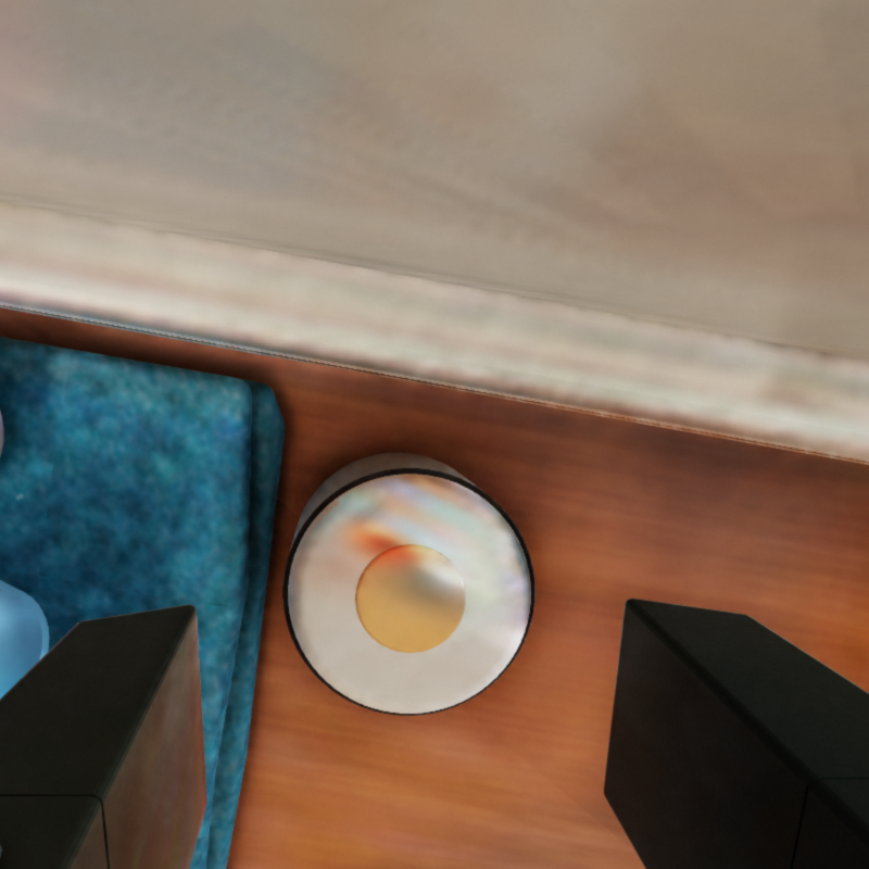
* **remaining stroke from the fingertips to the spot at x=187, y=404:** 31 mm
* **gripper move toward the spot at x=499, y=426:** right: 17 mm, then up: 23 mm, then forward: 37 mm
* **L/R offset from the fingertips to the spot at x=187, y=404:** left: 30 mm
* **wrist image vertical delta from the tool axis to the spot at x=187, y=404:** up: 27 mm
